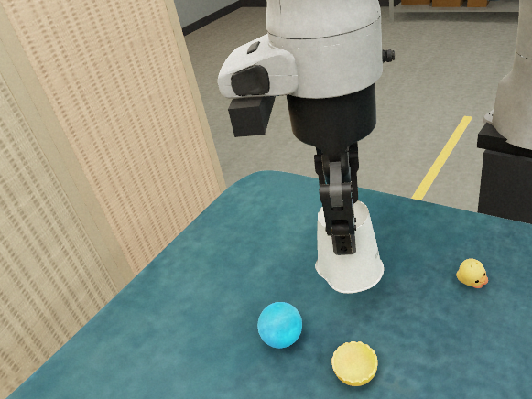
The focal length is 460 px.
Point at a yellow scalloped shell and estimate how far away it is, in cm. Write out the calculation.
Pixel: (359, 361)
Endpoints: (332, 363), (377, 363)
Apparent size = 377 - 332 = 45 px
Physical size ≈ 4.6 cm
Depth = focal length * physical size / apparent size = 460 * 4.6 / 45 = 47.0 cm
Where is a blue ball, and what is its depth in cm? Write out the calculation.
Pixel: (281, 317)
Endpoints: (263, 341), (295, 309)
Apparent size = sqrt((295 - 263)^2 + (341 - 309)^2) = 45 px
Physical size ≈ 4.8 cm
Depth = focal length * physical size / apparent size = 460 * 4.8 / 45 = 49.1 cm
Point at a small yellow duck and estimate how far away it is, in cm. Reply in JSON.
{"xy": [467, 275], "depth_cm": 53.8}
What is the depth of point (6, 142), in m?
0.929
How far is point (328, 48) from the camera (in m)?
0.320
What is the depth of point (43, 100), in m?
1.004
